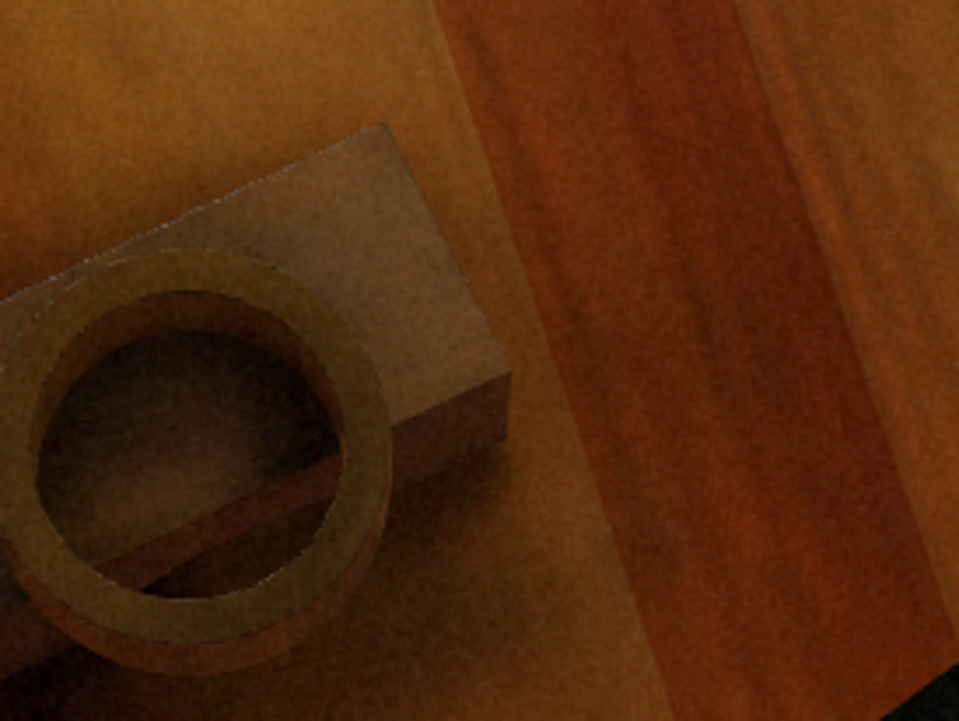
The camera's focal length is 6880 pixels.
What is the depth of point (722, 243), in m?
0.721
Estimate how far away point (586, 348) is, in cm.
71.8
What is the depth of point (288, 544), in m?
0.712
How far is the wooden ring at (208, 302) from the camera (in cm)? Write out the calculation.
Actual span ≈ 4.2 cm
Edge pixels: (187, 249), (187, 675)
Span in pixels = 675 - 249 = 426 px
Distance = focal length * actual span / span in pixels = 6880 * 4.2 / 426 = 67.8 cm
